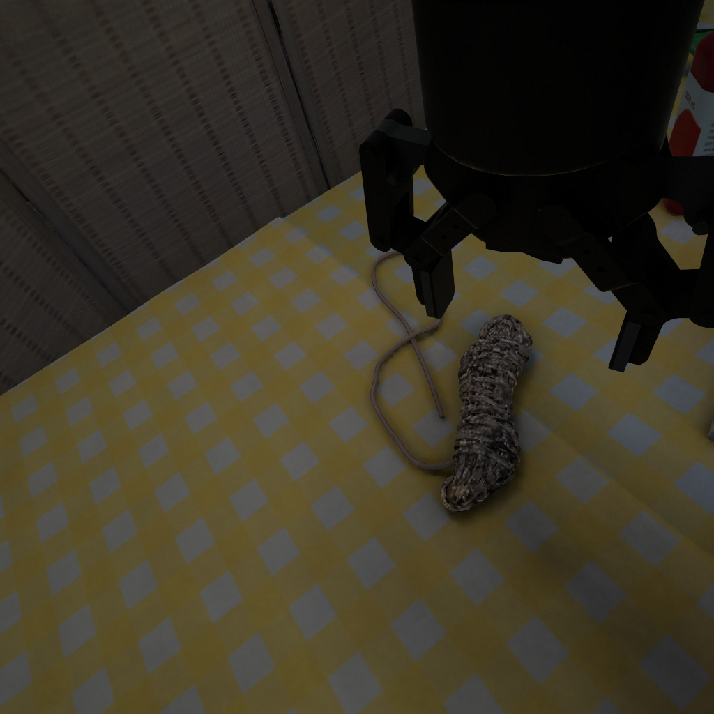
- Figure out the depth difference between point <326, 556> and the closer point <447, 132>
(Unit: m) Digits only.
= 0.238
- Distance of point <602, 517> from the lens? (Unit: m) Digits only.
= 0.354
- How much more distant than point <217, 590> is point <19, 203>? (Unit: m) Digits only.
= 0.355
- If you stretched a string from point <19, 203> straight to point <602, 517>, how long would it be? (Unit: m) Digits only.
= 0.867
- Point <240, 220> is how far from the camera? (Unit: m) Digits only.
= 0.994
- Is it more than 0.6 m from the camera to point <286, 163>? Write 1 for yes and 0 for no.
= 1
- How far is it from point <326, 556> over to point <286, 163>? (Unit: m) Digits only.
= 0.822
